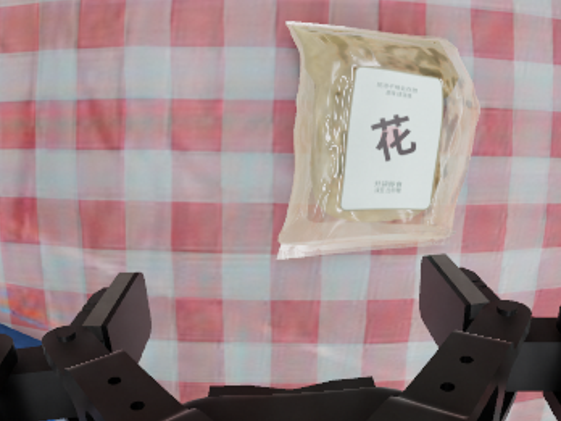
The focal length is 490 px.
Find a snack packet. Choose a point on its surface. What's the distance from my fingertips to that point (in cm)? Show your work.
Where the fingertips would meet: pixel (283, 286), depth ≈ 15.2 cm
Snack packet: pixel (353, 171), depth ≈ 23.5 cm
Ahead = object depth − fingertip depth = 23.5 − 15.2 = 8.3 cm
Right of the fingertips ≈ 3.5 cm
Down from the fingertips ≈ -3.4 cm
Distance = √(ahead² + right² + down²) = √(8.3² + 3.5² + (-3.4)²) = 9.6 cm
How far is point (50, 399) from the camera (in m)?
0.094
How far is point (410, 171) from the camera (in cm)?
23.5
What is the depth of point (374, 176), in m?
0.235
